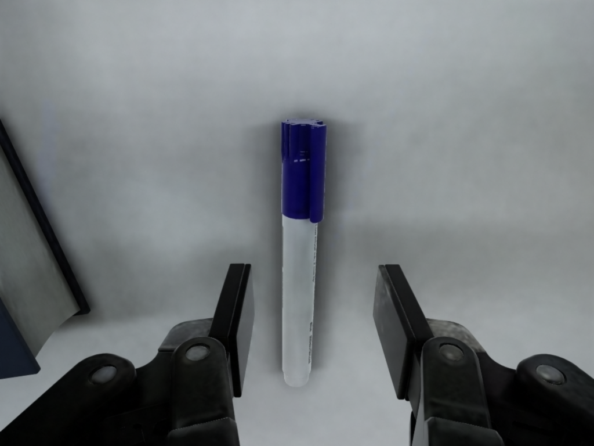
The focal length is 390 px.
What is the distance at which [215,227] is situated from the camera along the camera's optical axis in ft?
0.577

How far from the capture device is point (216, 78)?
5.93 inches

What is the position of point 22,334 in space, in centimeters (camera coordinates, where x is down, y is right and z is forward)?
(4.3, -10.6, 14.9)

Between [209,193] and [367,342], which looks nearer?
[209,193]

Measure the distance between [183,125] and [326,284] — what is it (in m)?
0.097

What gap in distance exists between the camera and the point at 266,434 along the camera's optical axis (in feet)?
0.750

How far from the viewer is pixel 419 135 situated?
0.522 ft

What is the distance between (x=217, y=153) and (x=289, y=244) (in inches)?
1.92

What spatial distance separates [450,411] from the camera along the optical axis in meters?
0.072

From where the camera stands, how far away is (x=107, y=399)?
0.246ft

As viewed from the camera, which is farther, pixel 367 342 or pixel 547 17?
pixel 367 342

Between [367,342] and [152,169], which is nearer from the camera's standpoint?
[152,169]

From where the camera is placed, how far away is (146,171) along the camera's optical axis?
165 millimetres

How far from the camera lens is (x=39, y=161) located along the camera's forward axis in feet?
0.537

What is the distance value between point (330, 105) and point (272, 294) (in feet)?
0.305

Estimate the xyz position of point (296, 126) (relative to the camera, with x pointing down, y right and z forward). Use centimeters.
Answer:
(-3.5, 0.0, 14.1)

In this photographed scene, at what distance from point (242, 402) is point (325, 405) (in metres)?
0.047
